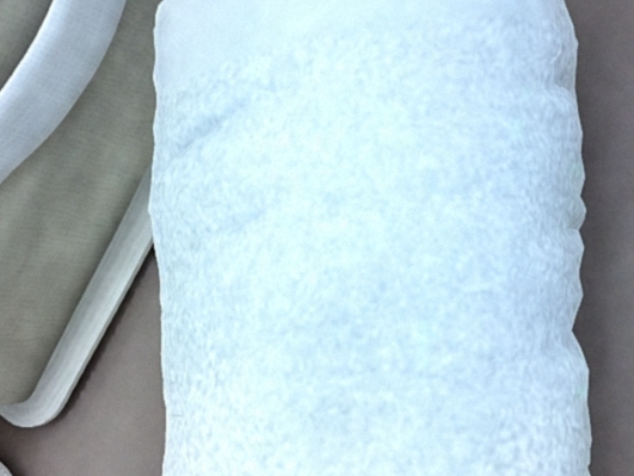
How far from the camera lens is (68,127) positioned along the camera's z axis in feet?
0.74

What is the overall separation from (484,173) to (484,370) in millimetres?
31

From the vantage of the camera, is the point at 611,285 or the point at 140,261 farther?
the point at 140,261

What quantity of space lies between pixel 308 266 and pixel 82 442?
0.469 ft

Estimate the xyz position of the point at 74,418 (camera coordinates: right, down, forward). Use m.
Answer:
(-0.068, 0.051, 0.266)

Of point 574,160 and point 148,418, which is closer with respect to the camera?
point 574,160

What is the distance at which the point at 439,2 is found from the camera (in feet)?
0.49

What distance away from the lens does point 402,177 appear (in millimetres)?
146

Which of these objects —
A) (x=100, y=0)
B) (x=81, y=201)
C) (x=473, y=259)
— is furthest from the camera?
(x=81, y=201)

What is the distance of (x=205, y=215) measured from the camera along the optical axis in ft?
0.52

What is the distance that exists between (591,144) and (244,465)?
0.372ft

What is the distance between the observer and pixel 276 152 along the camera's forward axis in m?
0.15

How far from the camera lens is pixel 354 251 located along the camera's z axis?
0.475ft

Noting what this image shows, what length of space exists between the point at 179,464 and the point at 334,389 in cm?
3.5

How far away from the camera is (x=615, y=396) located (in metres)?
0.20

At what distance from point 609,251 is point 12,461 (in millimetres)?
178

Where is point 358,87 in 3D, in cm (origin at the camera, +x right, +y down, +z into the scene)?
(0.7, -2.4, 14.9)

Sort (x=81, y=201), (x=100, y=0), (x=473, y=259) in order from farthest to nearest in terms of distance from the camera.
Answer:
(x=81, y=201) → (x=100, y=0) → (x=473, y=259)

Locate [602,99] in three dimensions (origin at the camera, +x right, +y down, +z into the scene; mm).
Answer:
(65, -32, 212)

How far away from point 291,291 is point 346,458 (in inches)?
1.07

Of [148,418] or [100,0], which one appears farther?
[148,418]

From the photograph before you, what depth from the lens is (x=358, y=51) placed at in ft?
0.49

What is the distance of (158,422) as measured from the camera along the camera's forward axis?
0.830 feet
